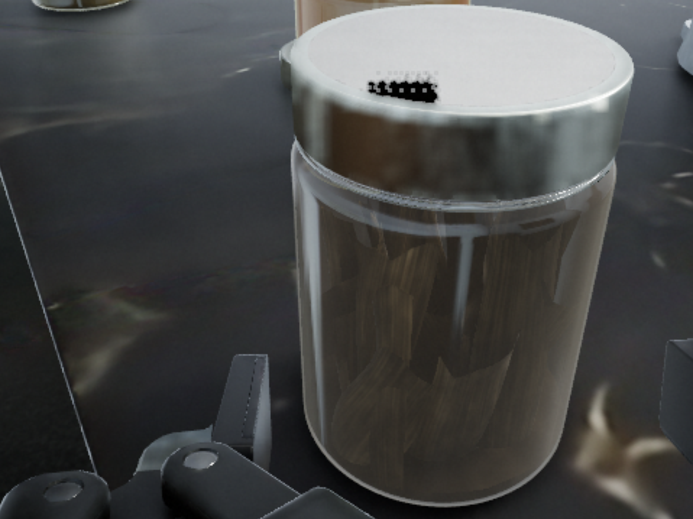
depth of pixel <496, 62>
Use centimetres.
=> 16.0 centimetres.
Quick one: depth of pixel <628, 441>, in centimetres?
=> Estimated at 22.1 centimetres.
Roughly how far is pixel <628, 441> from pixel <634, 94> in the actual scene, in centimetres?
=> Straight line: 29.4 centimetres.
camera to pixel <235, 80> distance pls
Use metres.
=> I'd estimate 0.475 metres.
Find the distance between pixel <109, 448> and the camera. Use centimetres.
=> 22.1 centimetres from the camera.
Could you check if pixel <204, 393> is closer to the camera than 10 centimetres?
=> Nope.
